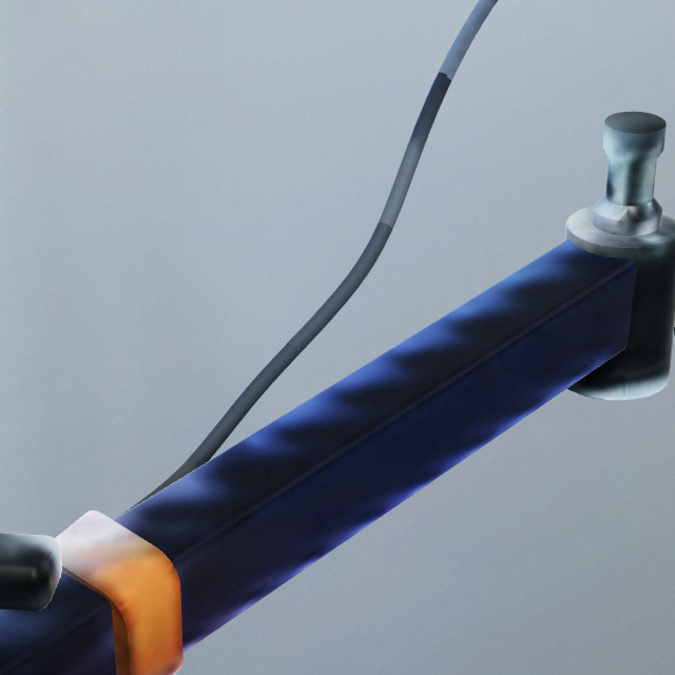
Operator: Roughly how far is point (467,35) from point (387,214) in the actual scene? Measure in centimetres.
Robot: 4.6 cm
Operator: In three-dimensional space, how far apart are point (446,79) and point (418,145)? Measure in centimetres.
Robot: 1.7 cm
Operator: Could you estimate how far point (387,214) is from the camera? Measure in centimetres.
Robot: 56.2 cm
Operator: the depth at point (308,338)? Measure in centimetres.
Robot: 55.0 cm
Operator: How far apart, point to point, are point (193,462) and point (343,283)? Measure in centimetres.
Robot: 5.6 cm
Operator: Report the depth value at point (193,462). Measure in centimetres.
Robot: 53.2 cm
